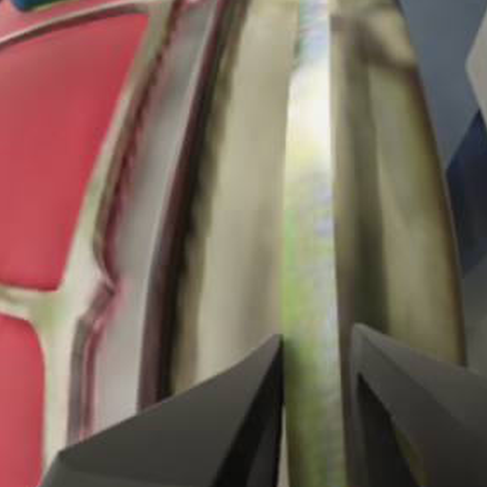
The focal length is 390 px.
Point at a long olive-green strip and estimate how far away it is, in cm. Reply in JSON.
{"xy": [324, 450], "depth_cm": 9.5}
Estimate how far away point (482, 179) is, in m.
0.292
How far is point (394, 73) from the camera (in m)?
0.201
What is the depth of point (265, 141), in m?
0.179
